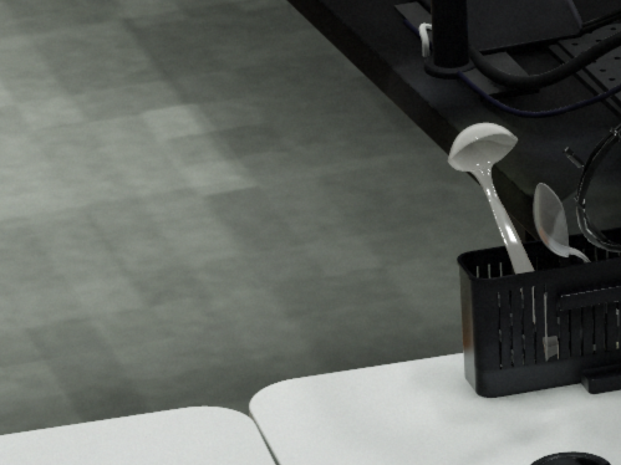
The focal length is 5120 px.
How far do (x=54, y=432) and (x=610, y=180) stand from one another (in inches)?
24.33

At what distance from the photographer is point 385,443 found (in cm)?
424.2

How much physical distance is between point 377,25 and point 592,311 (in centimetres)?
69.6

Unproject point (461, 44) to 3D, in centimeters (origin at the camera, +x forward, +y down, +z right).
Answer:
(484.9, -17.8, 14.2)

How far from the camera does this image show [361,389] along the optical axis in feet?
14.23

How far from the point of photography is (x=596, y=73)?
189.82 inches

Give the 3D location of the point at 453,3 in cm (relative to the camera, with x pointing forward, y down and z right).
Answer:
(482.9, -21.6, 13.5)

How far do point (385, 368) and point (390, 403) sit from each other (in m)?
0.07

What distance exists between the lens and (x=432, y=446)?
13.881 ft

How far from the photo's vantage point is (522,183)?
181.88 inches

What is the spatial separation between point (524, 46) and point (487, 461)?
0.79 meters

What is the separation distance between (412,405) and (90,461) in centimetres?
27.8

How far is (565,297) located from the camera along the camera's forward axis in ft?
14.03

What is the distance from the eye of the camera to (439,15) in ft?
15.87

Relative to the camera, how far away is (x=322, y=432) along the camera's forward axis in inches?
167.99

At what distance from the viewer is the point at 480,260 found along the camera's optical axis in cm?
431.7

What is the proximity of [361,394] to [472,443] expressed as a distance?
0.447 feet

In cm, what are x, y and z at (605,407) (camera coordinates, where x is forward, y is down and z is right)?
(428.3, 14.6, 24.7)
